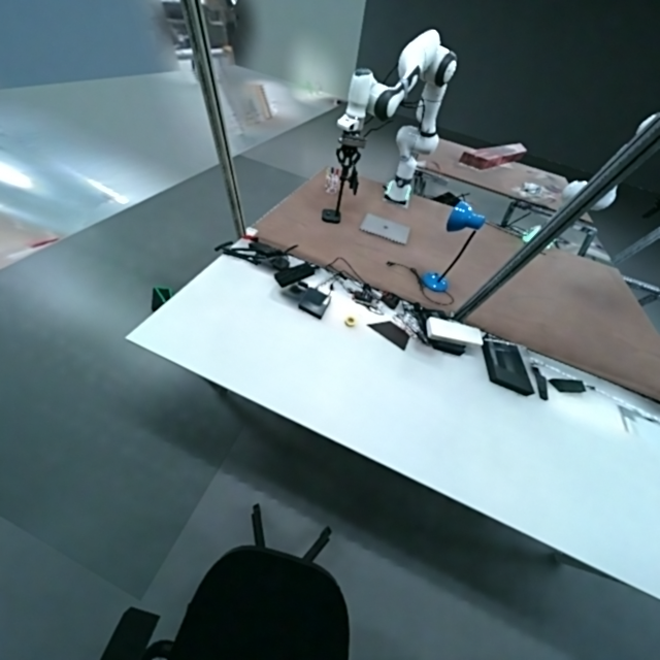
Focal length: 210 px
Input: What's the depth of the grey laptop at column 395, row 231 in this frame in meters?
Output: roughly 1.375 m
Input: Along the viewing direction, how far away is the white rectangular box at column 457, row 335 in meters?
Output: roughly 0.894 m
Input: Depth of pixel column 566, row 353 from the viewer in meters?
Output: roughly 1.029 m
Input: Which of the black stand at column 331, row 217 and the blue desk lamp at column 436, row 282 is the camera farther from?
Output: the black stand
Input: Which is closest to the camera between pixel column 580, row 454 and pixel column 369, row 475?
Output: pixel column 580, row 454
Input: Depth to pixel column 493, row 287, please. In meters, please.
Output: roughly 0.848 m
